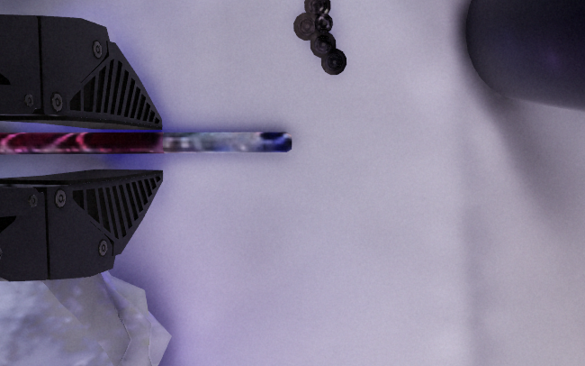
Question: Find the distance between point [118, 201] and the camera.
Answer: Estimated at 173 mm.

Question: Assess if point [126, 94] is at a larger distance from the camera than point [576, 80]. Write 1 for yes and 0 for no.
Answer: 1

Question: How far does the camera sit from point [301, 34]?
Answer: About 208 mm from the camera.

